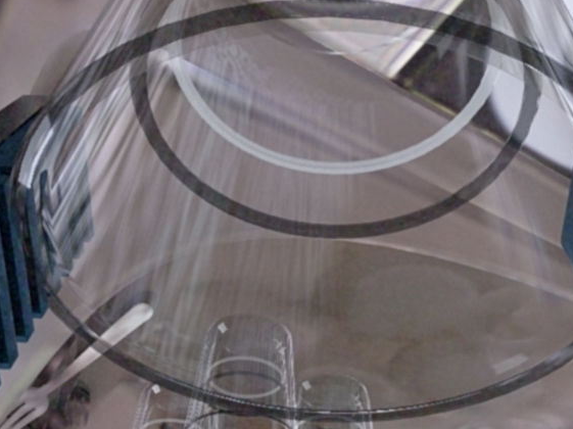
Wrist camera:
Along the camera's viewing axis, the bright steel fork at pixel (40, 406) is 0.463m out.
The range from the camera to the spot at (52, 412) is 0.478m.
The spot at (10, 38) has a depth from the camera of 0.188m.
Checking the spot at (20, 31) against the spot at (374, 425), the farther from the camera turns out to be the spot at (374, 425).
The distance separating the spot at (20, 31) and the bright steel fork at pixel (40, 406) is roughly 0.331m.
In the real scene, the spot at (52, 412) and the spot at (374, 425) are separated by 0.205m, point to point.
